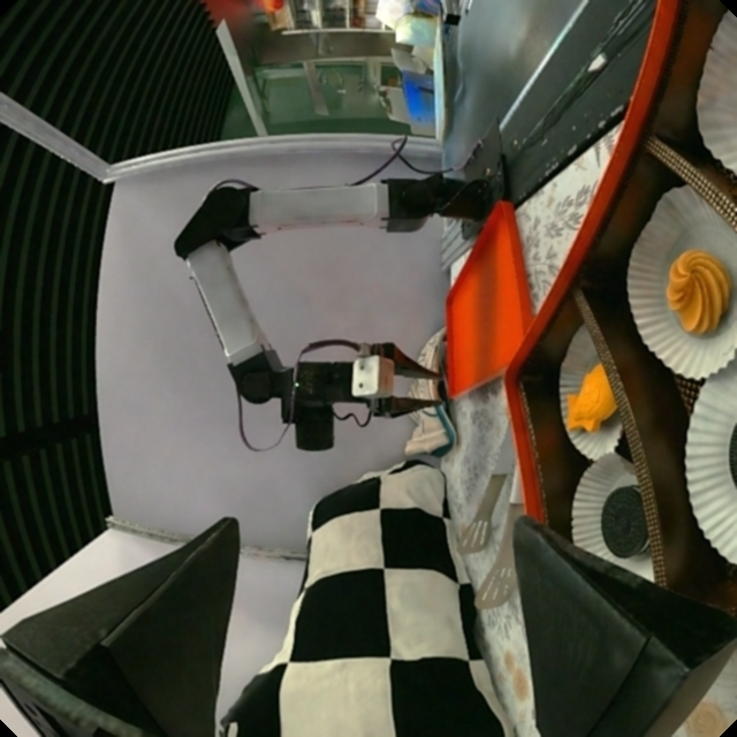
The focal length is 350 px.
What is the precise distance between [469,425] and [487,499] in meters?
0.182

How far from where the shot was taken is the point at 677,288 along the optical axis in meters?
0.126

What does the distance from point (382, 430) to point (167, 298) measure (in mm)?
634

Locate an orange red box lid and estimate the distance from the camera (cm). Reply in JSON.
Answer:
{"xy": [484, 332], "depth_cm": 49.7}

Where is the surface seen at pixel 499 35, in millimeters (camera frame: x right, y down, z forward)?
(185, -471, 310)

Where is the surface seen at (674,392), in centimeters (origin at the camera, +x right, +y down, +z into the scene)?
(16.8, 1.3, 14.1)

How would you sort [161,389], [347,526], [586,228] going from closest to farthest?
1. [586,228]
2. [347,526]
3. [161,389]

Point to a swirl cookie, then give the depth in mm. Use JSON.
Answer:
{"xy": [698, 276], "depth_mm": 109}

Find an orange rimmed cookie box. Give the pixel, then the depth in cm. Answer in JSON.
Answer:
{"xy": [621, 165], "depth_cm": 12.2}

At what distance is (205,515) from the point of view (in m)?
0.821

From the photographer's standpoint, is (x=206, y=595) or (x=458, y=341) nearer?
(x=206, y=595)

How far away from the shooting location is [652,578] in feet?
0.411

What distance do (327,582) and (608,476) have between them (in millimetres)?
428

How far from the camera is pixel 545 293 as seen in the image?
314 millimetres

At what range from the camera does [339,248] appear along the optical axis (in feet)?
2.560

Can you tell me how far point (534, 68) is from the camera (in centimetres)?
25.1

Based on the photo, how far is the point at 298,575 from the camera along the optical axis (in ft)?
2.475

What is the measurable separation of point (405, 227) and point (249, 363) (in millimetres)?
294

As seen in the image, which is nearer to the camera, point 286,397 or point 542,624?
point 542,624

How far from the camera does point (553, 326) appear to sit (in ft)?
0.720
